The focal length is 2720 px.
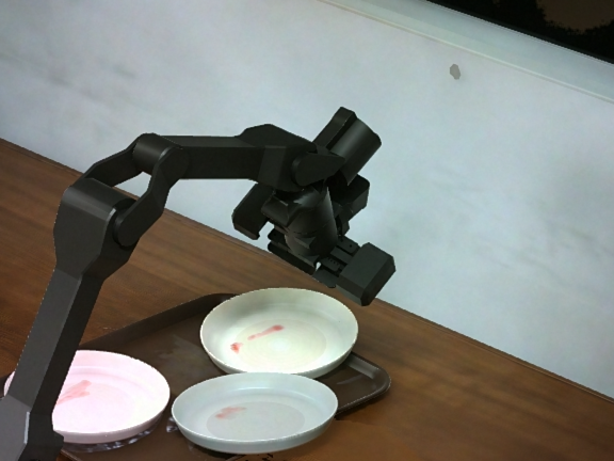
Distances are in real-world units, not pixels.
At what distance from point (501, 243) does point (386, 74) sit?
244mm

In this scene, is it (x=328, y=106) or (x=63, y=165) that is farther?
(x=63, y=165)

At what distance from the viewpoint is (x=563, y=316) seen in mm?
3169

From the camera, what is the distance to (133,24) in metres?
3.475

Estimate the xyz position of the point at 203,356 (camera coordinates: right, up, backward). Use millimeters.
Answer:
(-122, -148, -3187)

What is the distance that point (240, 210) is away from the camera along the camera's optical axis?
9.822 ft

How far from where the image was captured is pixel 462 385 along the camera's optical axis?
3.166 meters

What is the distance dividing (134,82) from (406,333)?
520 millimetres

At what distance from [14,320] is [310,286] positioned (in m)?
0.375

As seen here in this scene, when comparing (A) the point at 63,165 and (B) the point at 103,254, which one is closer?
(B) the point at 103,254

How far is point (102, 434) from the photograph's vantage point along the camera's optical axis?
117.22 inches

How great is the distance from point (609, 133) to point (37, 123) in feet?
3.047

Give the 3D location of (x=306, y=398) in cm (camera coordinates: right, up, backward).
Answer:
(-0.1, -19.0, -308.7)

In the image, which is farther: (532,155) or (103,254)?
(532,155)

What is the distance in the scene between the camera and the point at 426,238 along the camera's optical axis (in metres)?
3.268

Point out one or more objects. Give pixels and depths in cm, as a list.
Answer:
- pale grey plate (253, 416): 304.9 cm
- cream-white plate (285, 316): 325.3 cm

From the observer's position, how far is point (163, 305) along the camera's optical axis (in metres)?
3.303

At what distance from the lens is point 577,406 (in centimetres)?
313.8
